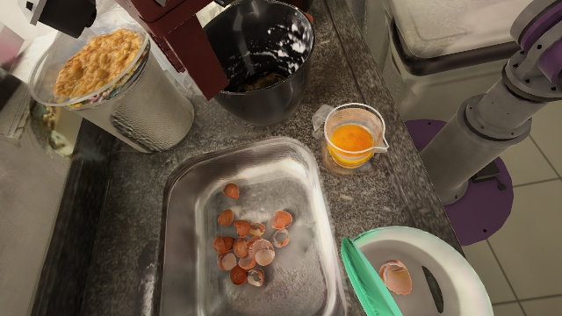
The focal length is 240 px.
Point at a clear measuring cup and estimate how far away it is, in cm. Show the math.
Position in the image: (357, 118)
Edges: (325, 135), (384, 124)
Apparent span = √((384 − 325)² + (135 − 124)²) = 60 px
True span ≈ 9.9 cm
Depth = focal length × true span ÷ apparent span = 240 × 9.9 ÷ 60 = 39.6 cm
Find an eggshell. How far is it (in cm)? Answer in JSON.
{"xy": [226, 258], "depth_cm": 57.4}
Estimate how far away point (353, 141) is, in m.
0.441
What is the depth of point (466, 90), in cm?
103.3
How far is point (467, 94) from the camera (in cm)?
106.0
